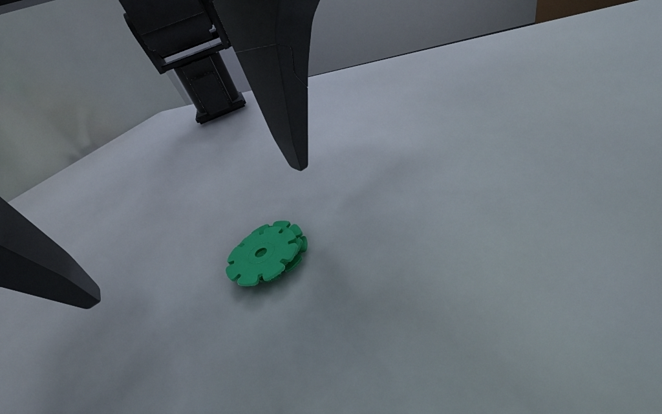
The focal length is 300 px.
The vector from the green notched disc at pixel column 254, row 246 to the spot at pixel column 353, row 224 has a length of 4.7 cm.
The spot at pixel column 353, row 224 and the spot at pixel column 443, row 78 differ in depth, and the closer of them is the spot at pixel column 353, row 224.
The z-distance from the camera to the green notched disc at pixel column 254, row 246 is 13.6 cm.
Of the spot at pixel column 107, row 405 and the spot at pixel column 570, row 92, the one sitting further away is the spot at pixel column 570, row 92.
